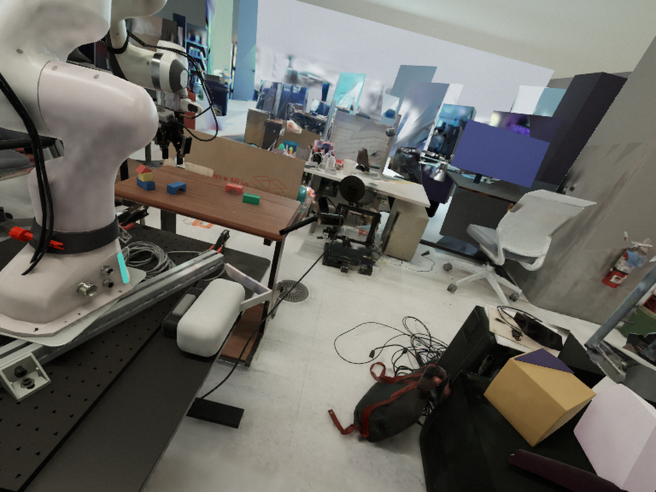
How much extra distance from the camera does the black disc at [354, 184] have compared with the spot at pixel [44, 234]?
=> 1590 millimetres
How far is the grey rucksack at [383, 416] from where the picture was taken?
=> 1143 millimetres
Give me the depth of the tan block at [545, 383].
=> 901 millimetres
Is the spot at pixel [129, 60] more remote from the camera than the white rounded box at [209, 319]? Return a boolean.
=> True
how far is it the black disc at [354, 184] to the tan block at [545, 383]
=> 1505 millimetres
